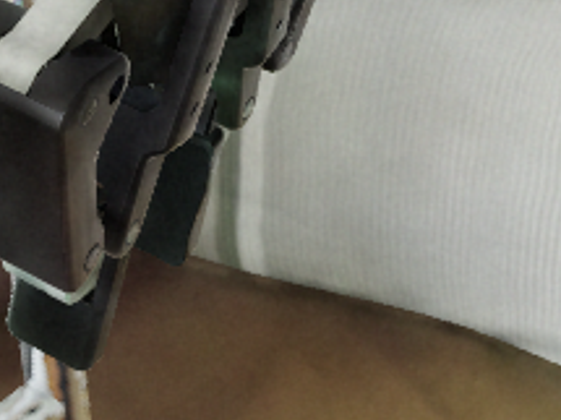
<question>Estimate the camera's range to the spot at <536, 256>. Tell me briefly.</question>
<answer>The camera sees the spot at <536, 256> at a depth of 4.4 feet.</answer>
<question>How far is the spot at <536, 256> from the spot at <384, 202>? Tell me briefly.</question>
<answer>The spot at <384, 202> lies at a distance from the spot at <536, 256> of about 0.5 feet.</answer>
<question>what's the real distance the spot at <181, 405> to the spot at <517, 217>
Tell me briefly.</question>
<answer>The distance of the spot at <181, 405> from the spot at <517, 217> is about 1.0 feet.</answer>
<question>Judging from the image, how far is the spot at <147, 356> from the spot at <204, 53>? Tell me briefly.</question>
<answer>The Euclidean distance from the spot at <147, 356> to the spot at <204, 53> measures 3.6 feet.</answer>
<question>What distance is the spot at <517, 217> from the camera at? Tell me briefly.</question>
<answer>The range from the camera to the spot at <517, 217> is 4.4 feet.</answer>
